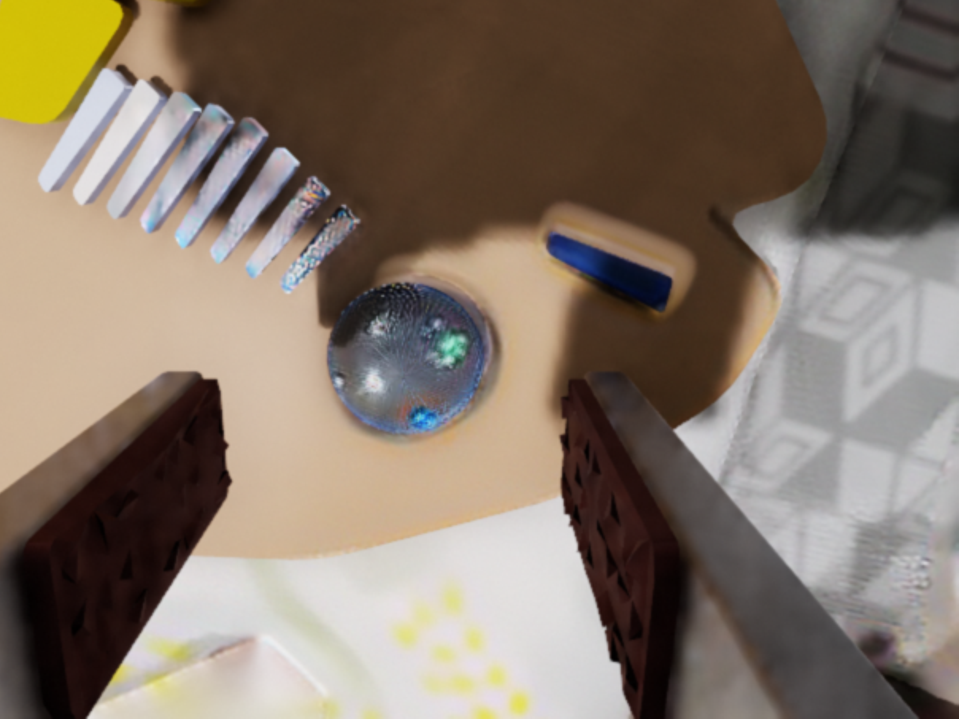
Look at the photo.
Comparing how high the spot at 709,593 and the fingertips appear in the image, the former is lower.
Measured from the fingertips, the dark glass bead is 3.0cm away.
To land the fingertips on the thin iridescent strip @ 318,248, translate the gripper 1.6cm left, 2.0cm up and 3.7cm forward.
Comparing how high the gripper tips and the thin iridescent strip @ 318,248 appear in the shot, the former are lower.
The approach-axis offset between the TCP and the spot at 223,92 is 4.1cm.
